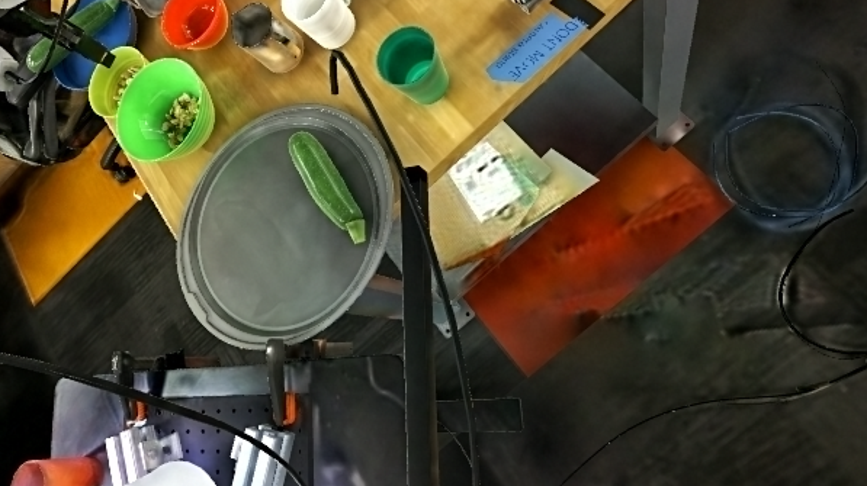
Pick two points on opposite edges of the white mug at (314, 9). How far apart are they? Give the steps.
Physical span: about 9.0 cm
Endpoints: (282, 9), (349, 9)
Span in pixels = 349 - 282 = 67 px
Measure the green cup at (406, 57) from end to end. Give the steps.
Physical span: about 9.9 cm
Endpoints: (393, 31), (429, 104)
Span in pixels = sqrt((429 - 393)^2 + (104 - 31)^2) = 81 px
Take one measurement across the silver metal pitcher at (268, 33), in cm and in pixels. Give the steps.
Physical span: about 6.2 cm
Endpoints: (251, 54), (281, 20)
Span in pixels = sqrt((281 - 251)^2 + (54 - 20)^2) = 45 px
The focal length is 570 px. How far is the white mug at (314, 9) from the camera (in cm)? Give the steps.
Depth = focal length * physical span / span in pixels = 570 * 9.0 / 67 = 76.6 cm
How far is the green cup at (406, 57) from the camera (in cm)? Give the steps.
Depth = focal length * physical span / span in pixels = 570 * 9.9 / 81 = 69.7 cm
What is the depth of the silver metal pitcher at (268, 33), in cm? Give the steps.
Depth = focal length * physical span / span in pixels = 570 * 6.2 / 45 = 78.5 cm
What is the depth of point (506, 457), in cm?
135.8
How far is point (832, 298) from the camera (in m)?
1.18
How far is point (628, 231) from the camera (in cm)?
134.5
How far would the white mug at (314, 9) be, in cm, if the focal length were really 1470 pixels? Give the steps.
Depth = focal length * physical span / span in pixels = 1470 * 9.0 / 67 = 197.5 cm
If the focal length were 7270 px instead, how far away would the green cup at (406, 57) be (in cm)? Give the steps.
Depth = focal length * physical span / span in pixels = 7270 * 9.9 / 81 = 888.6 cm
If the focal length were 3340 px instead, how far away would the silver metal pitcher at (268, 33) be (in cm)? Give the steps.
Depth = focal length * physical span / span in pixels = 3340 * 6.2 / 45 = 460.2 cm
